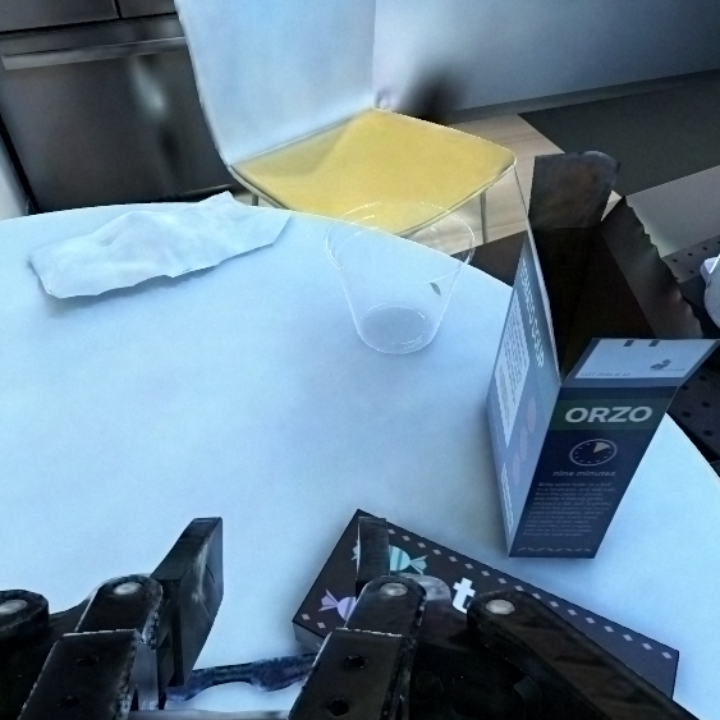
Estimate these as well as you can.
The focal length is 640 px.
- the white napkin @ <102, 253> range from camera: 488 mm
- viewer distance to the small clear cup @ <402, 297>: 381 mm
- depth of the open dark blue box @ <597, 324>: 319 mm
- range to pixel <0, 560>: 331 mm
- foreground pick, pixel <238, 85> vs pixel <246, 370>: pixel <246, 370>
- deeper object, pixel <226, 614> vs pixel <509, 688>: pixel <226, 614>
